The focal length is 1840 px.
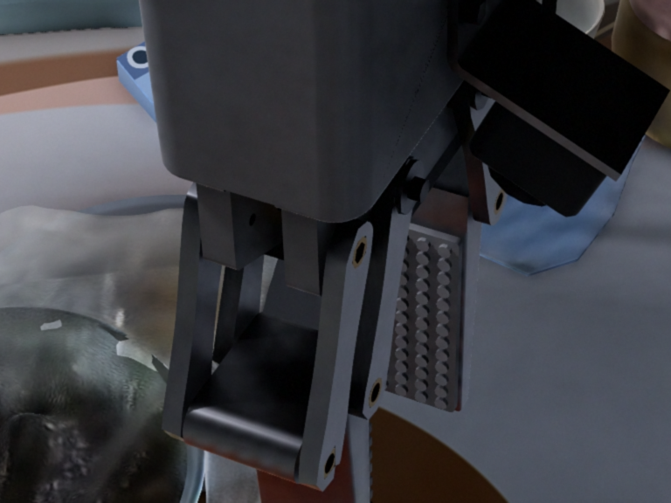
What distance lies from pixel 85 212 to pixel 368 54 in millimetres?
613

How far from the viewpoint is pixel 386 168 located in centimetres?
31.3

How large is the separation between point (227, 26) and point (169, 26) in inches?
0.44

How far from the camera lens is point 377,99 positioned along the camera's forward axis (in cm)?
29.8

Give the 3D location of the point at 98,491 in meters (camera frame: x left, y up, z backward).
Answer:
(0.087, -0.088, -0.679)

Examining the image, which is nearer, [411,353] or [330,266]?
[330,266]

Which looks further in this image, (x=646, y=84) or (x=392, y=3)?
(x=646, y=84)

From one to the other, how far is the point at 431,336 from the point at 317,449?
0.090 m

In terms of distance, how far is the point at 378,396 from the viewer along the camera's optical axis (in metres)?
0.358

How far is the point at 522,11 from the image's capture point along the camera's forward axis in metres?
0.334

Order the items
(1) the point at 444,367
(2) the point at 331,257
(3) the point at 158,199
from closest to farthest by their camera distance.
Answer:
(2) the point at 331,257, (1) the point at 444,367, (3) the point at 158,199

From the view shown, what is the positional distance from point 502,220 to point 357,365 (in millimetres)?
540

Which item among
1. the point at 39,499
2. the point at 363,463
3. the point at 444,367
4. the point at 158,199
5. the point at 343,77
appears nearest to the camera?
the point at 343,77

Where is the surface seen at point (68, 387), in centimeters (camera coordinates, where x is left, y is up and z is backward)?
(10.3, -5.2, -71.1)

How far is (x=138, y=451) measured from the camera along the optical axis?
0.697m

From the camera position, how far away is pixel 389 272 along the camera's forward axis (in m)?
0.343

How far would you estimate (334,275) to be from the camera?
0.322 metres

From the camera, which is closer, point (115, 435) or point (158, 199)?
point (115, 435)

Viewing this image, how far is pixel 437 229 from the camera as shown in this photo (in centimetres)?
40.2

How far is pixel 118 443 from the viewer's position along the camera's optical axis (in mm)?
699

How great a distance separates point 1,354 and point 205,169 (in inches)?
17.03

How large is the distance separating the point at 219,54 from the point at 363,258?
0.052 m

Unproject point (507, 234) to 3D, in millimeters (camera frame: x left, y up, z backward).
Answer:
(-82, 8, -874)
